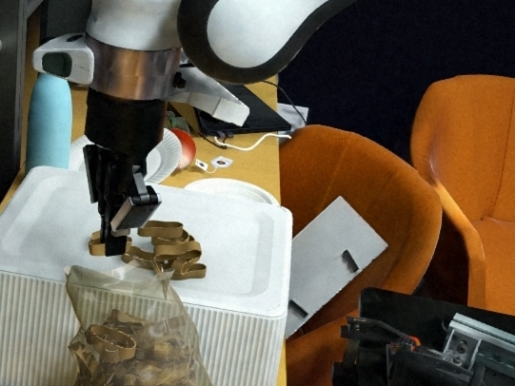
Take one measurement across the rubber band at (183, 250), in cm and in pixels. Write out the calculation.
Physical span ~ 5.3 cm
Endpoints: (154, 252), (200, 249)
Apparent span = sqrt((200 - 154)**2 + (252 - 249)**2) = 46 px
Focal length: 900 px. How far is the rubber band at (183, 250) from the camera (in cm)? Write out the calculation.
Distance from the camera = focal length * physical span / apparent span = 900 * 5.3 / 46 = 103.7 cm
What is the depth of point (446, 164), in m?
2.217
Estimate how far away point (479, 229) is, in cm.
222.9
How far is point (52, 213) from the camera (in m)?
1.122
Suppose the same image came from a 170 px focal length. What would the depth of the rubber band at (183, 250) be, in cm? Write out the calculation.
Distance from the camera = focal length * physical span / apparent span = 170 * 5.3 / 46 = 19.6 cm
